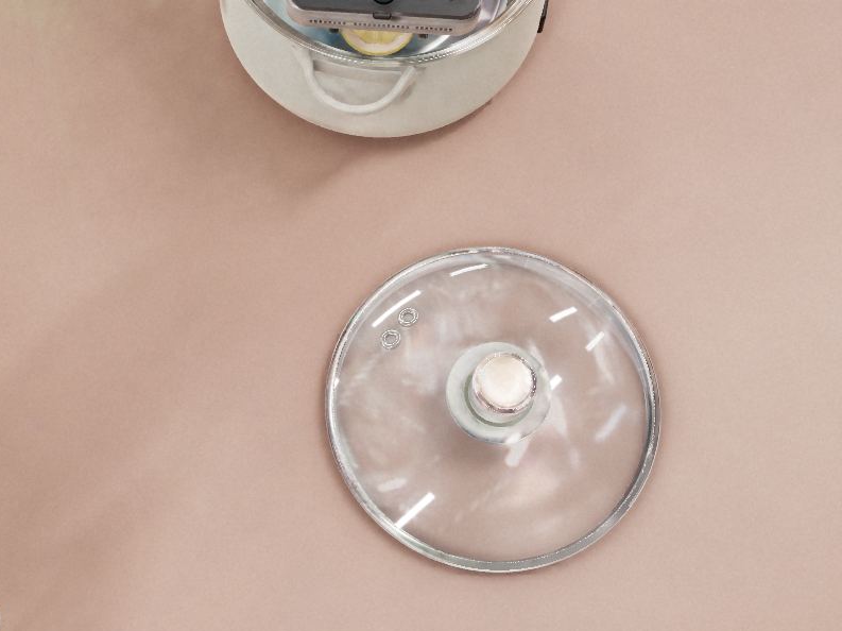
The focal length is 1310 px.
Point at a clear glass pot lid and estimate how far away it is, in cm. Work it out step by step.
Position in the image: (530, 432)
Endpoints: (373, 290), (611, 528)
Apparent span = √((611 − 373)² + (528 − 290)²) = 337 px
Actual span ≈ 24.0 cm
Depth = focal length × actual span ÷ apparent span = 1310 × 24.0 ÷ 337 = 93.3 cm
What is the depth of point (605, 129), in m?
1.014
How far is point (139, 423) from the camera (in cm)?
95.7
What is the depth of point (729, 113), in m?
1.016
